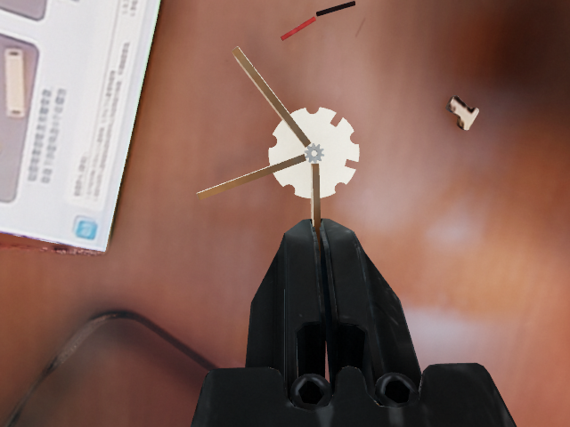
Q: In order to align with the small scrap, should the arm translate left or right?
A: right
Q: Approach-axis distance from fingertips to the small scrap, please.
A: about 3.4 cm
